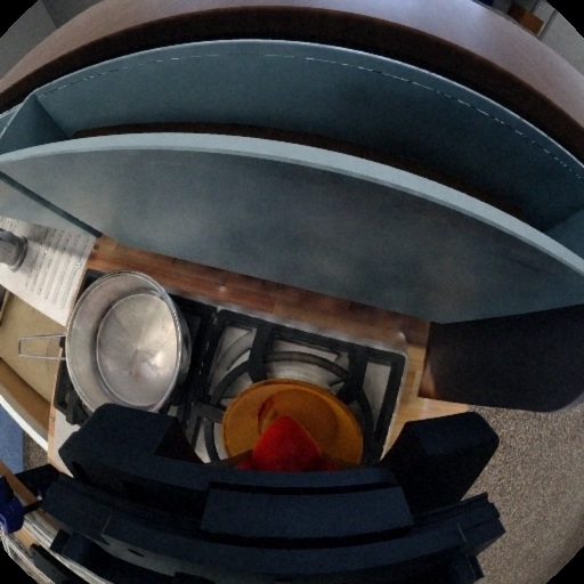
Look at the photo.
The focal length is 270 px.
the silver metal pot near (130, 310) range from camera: 0.170 meters
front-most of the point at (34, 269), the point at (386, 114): The point at (386, 114)
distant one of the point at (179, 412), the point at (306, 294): The point at (306, 294)
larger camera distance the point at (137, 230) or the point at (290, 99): The point at (137, 230)
